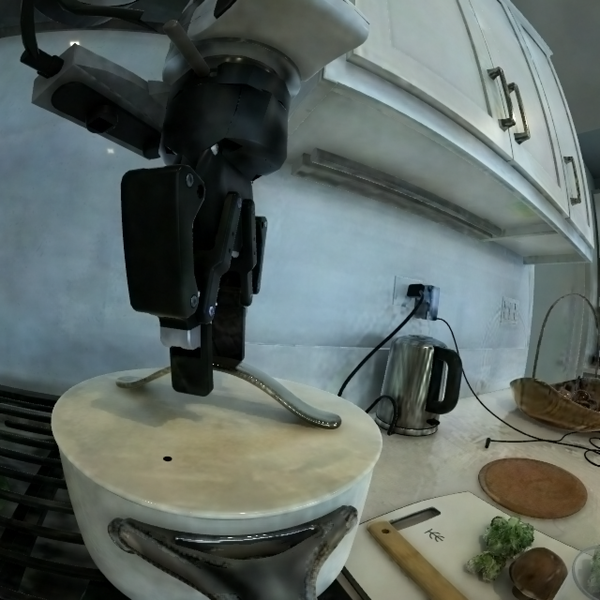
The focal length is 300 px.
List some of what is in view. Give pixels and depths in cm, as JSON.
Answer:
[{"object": "steel electric kettle", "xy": [412, 379], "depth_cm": 53.2}, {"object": "hob grate", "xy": [37, 502], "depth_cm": 14.1}, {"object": "cabinet door", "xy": [506, 39], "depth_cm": 49.1}, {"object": "wooden spatula", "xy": [434, 588], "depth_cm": 14.6}, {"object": "brown basket", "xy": [526, 393], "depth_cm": 59.7}]

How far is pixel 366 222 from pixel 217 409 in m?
0.580

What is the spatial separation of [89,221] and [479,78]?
2.478 feet

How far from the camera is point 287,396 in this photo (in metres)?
0.171

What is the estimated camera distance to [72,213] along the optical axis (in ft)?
1.321

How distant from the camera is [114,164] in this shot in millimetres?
427

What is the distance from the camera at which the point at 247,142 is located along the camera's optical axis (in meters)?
0.129

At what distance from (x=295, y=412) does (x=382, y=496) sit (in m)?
0.270

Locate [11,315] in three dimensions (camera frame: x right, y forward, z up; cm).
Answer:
(-50.7, 35.9, -2.7)

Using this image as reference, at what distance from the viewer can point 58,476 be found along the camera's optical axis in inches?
8.09

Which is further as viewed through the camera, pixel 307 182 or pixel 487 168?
pixel 307 182

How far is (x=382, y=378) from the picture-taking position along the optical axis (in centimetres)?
66.3

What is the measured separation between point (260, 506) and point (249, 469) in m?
0.025

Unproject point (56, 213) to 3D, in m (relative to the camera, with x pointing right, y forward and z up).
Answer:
(-0.422, 0.389, 0.150)

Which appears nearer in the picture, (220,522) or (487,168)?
(220,522)

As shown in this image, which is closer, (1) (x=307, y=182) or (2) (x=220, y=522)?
(2) (x=220, y=522)

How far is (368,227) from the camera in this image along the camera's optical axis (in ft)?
2.172

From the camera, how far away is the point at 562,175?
540 mm
